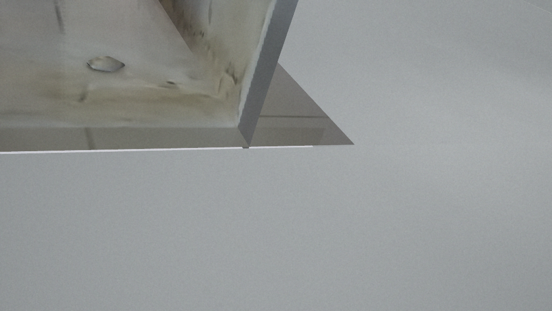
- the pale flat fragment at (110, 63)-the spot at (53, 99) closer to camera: the spot at (53, 99)
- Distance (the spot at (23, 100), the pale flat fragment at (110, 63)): 4.5 in
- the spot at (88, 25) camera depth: 22.2 in
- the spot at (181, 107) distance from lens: 18.2 in
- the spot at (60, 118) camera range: 15.2 in
